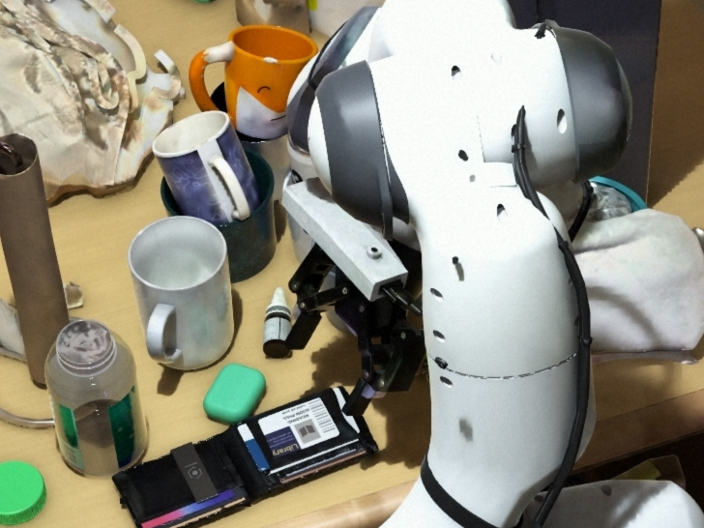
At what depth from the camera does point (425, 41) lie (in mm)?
2068

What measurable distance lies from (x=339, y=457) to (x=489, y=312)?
0.731m

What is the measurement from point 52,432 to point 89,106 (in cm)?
33.8

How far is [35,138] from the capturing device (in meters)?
2.850

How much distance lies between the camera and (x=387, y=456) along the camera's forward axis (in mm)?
2674

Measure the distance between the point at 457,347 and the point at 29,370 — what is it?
2.803 ft

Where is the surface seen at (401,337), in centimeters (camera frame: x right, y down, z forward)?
(4.2, 6.2, 253.2)

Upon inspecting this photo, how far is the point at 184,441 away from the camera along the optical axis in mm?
2700

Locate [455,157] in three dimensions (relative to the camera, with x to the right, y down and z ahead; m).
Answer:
(0.069, -0.071, 1.981)

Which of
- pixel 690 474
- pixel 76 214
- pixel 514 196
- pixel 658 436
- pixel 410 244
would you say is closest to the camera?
pixel 514 196

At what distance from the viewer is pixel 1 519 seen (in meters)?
2.645

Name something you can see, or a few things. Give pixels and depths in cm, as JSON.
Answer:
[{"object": "black wallet", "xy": [210, 473], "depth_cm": 265.7}, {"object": "clear bottle", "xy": [89, 357], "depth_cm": 256.8}, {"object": "large white-grey mug", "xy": [187, 268], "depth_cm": 276.2}]

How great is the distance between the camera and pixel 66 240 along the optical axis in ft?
9.413

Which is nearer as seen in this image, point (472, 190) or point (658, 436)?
point (472, 190)

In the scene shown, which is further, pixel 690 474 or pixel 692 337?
pixel 690 474

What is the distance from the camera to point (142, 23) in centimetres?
305.8

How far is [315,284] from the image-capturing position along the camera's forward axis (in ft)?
8.652

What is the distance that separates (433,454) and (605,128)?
0.832 ft
